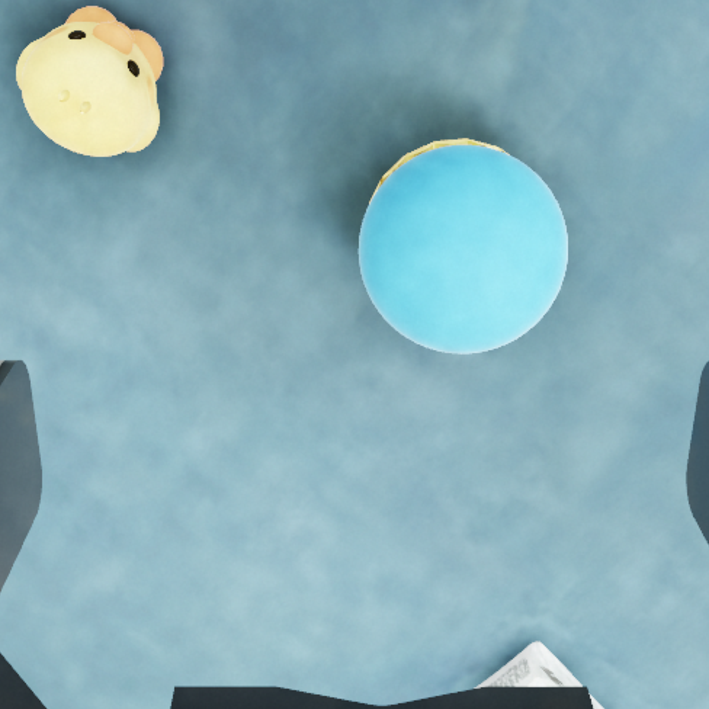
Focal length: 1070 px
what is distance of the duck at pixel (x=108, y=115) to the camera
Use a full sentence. The duck at pixel (x=108, y=115) appears at a camera distance of 250 mm.
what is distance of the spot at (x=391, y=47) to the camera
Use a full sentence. The spot at (x=391, y=47) appears at a camera distance of 270 mm.
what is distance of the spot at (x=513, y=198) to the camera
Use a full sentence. The spot at (x=513, y=198) appears at a camera distance of 238 mm.
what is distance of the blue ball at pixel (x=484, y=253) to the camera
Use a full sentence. The blue ball at pixel (x=484, y=253) appears at a camera distance of 235 mm.
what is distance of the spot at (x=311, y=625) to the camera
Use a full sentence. The spot at (x=311, y=625) appears at a camera distance of 348 mm.
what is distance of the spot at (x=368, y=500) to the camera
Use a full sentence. The spot at (x=368, y=500) appears at a camera distance of 328 mm.
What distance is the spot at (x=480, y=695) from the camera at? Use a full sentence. The camera sees the spot at (x=480, y=695) at a depth of 80 mm.
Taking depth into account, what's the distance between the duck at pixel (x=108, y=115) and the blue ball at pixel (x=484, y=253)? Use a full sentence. The actual distance between the duck at pixel (x=108, y=115) and the blue ball at pixel (x=484, y=253) is close to 94 mm.
